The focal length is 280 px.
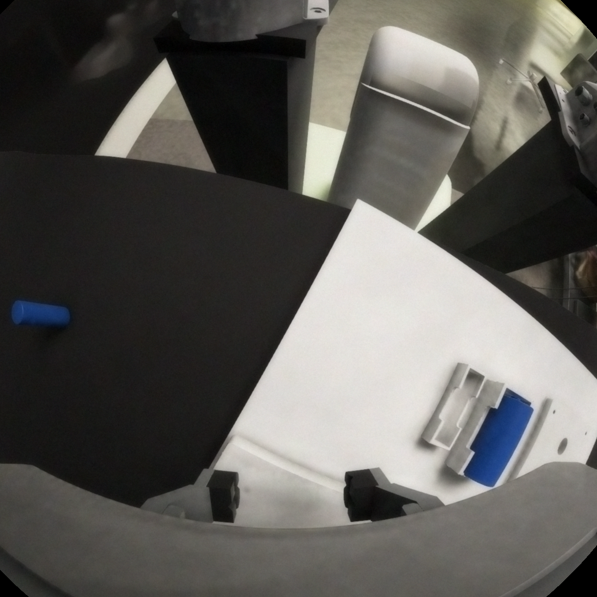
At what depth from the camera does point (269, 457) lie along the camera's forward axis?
0.463ft

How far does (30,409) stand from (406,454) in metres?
0.31

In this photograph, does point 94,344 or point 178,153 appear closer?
point 94,344

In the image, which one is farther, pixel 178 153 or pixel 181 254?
pixel 178 153

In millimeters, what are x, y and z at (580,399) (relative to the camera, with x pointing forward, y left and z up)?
(158, -282, -102)

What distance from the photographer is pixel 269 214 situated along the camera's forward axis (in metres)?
0.17

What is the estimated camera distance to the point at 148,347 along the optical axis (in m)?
0.16

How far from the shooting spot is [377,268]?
16.4 centimetres

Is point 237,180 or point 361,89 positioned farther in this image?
point 361,89

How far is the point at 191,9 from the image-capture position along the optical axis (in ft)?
0.46

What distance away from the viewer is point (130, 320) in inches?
6.34

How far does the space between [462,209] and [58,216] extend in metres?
0.67

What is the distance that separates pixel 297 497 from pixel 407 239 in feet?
0.57

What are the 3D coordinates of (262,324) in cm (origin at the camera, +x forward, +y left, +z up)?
(16.4, 2.2, -1.6)

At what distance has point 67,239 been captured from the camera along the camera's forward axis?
165mm

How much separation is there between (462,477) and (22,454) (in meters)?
0.39

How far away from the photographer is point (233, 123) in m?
0.31

